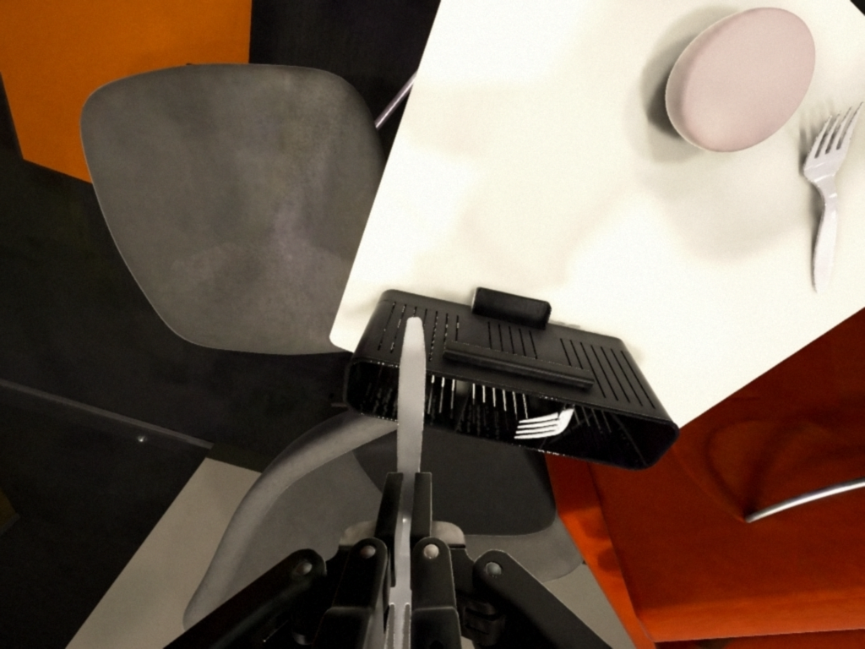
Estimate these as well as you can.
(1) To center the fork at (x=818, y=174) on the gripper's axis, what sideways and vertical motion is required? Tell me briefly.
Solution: You'd move 0.303 m right and 0.159 m up.
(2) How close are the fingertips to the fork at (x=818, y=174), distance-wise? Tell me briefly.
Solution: About 0.373 m.
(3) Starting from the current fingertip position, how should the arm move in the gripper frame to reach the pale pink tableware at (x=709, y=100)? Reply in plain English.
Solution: 0.182 m right, 0.194 m up and 0.108 m forward, relative to the hand.
